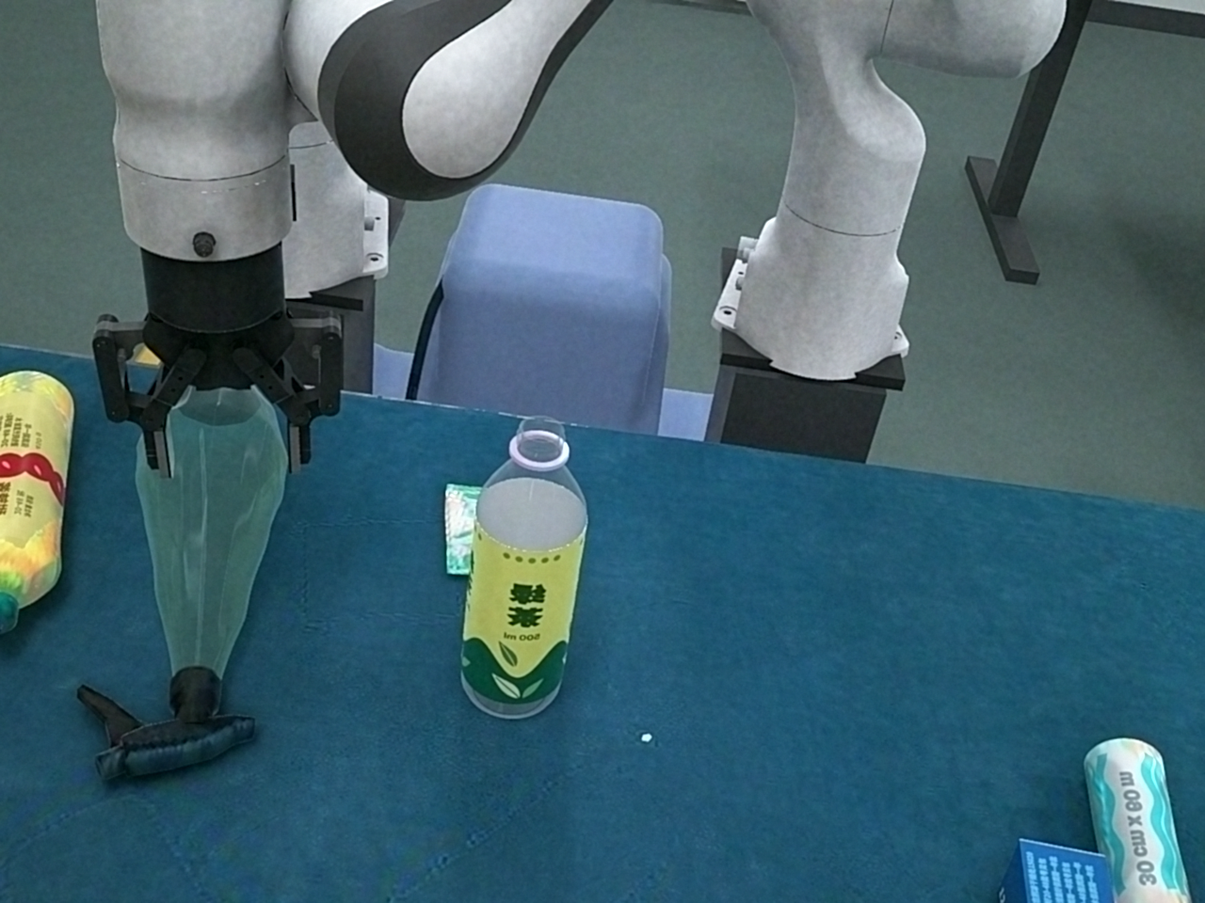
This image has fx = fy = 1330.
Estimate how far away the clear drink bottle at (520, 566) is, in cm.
79.3
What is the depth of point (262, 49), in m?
0.648
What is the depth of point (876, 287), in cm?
118.5
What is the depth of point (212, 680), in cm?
81.6
